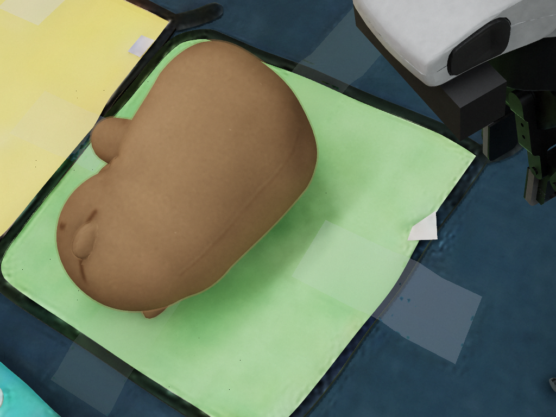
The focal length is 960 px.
est. distance the brown plush toy at pixel [126, 228] to the point at [522, 347] ... 0.284 m
true distance the point at [484, 323] to the point at [507, 76] ... 0.254 m
camera range to the point at [366, 370] ... 0.675 m
the point at [360, 163] to the point at [32, 221] dist ... 0.271 m
foreground pick, the brown plush toy at pixel [126, 228] vs the point at [507, 76] ... The point at [507, 76]
foreground pick, the point at [360, 163] vs the point at [49, 43] ... The point at [360, 163]
the point at [32, 221] vs the point at [522, 347] farther ... The point at [32, 221]
distance from camera to the point at [484, 323] ... 0.678 m
